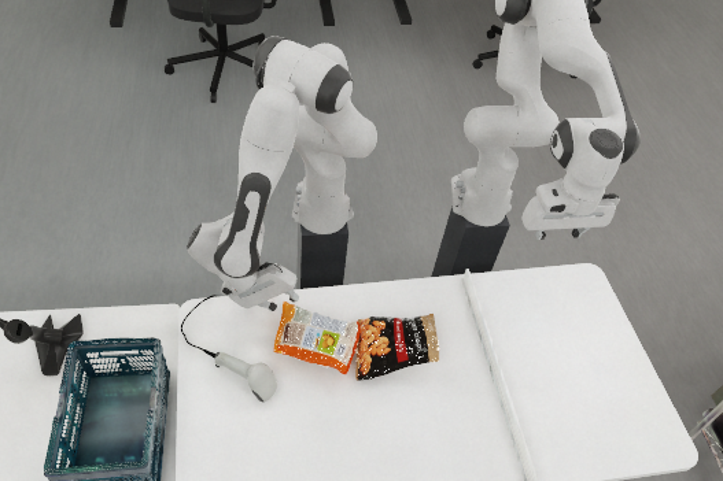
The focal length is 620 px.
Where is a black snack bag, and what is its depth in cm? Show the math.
Pixel: (387, 351)
Edges: (356, 349), (438, 345)
Span in pixels = sqrt((438 - 356)^2 + (349 - 345)^2) = 82 px
Real span ≈ 20.5 cm
Depth = focal length * real span / span in pixels = 620 * 20.5 / 82 = 155.0 cm
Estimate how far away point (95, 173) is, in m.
2.964
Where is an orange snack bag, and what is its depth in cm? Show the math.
Pixel: (302, 328)
Edges: (278, 327), (355, 348)
Span in pixels = sqrt((355 - 278)^2 + (348 - 327)^2) = 80 px
Real span ≈ 19.8 cm
Depth = focal length * real span / span in pixels = 620 * 19.8 / 80 = 153.4 cm
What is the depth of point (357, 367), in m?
1.525
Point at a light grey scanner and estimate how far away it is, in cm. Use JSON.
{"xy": [258, 374], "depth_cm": 143.0}
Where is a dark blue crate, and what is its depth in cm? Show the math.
Pixel: (122, 425)
Edges: (57, 405), (167, 414)
Span in pixels = sqrt((167 - 57)^2 + (414 - 405)^2) = 110 px
Real span ≈ 24.9 cm
Depth = focal length * real span / span in pixels = 620 * 24.9 / 110 = 140.3 cm
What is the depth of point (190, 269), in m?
2.636
